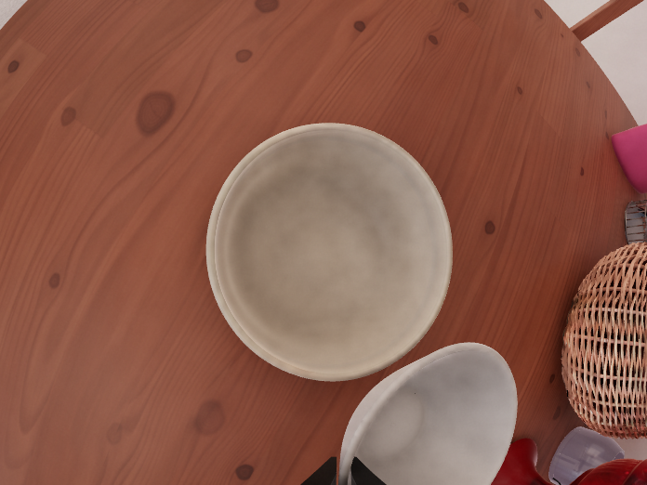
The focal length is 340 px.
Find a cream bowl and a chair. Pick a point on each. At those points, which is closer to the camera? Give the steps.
Cream bowl: at (306, 255), depth ≈ 19.9 cm
Chair: at (608, 14), depth ≈ 38.5 cm
Compare the depths: 19.9 < 38.5
Answer: cream bowl
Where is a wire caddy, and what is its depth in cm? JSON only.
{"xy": [631, 235], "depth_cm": 35.0}
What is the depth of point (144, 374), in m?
0.165
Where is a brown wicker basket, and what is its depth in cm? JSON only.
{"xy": [628, 251], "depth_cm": 24.3}
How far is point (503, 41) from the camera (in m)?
0.291
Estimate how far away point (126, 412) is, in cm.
15.8
